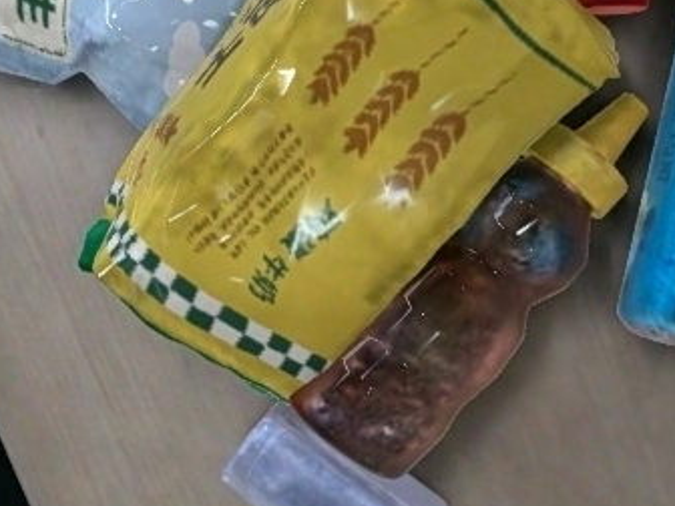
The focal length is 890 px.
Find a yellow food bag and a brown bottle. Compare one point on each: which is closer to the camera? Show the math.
Yellow food bag: pixel (471, 61), depth ≈ 26.3 cm
Brown bottle: pixel (471, 276), depth ≈ 30.1 cm
Comparison: 26.3 < 30.1
Closer to the camera: yellow food bag
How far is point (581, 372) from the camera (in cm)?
35.3
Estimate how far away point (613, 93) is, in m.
0.334
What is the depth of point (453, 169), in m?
0.278
